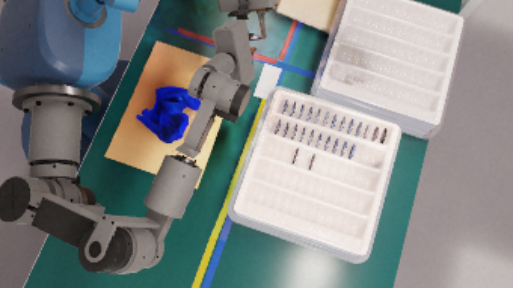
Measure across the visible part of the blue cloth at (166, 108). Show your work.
Physical span ≈ 10.6 cm
Edges: (155, 100), (187, 125)
Apparent span = sqrt((187 - 155)^2 + (125 - 100)^2) = 41 px
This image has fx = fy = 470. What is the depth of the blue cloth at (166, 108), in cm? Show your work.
Distance from the camera = focal length * physical span / apparent span = 470 * 10.6 / 41 = 121.5 cm
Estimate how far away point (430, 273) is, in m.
1.910
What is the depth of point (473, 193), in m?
2.017
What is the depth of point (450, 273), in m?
1.914
